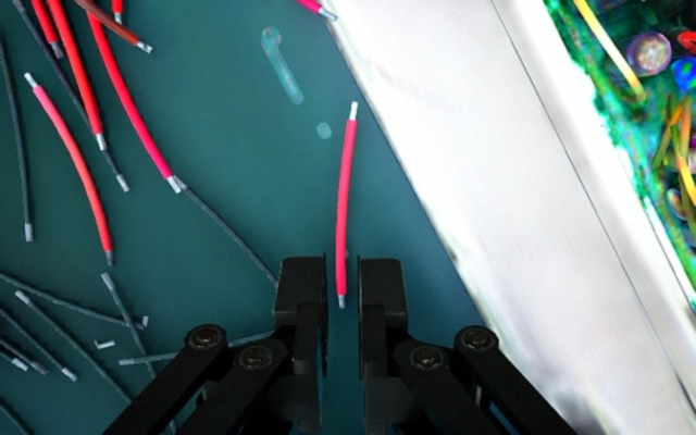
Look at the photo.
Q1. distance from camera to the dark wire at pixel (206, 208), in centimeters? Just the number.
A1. 18.1

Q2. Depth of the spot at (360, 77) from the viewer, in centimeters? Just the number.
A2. 18.8

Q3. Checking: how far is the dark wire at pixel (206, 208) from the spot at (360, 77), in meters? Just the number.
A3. 0.051

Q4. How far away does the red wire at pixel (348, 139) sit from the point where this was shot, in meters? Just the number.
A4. 0.179

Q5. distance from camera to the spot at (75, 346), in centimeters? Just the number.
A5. 18.6

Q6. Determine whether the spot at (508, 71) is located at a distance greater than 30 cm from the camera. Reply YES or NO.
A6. NO

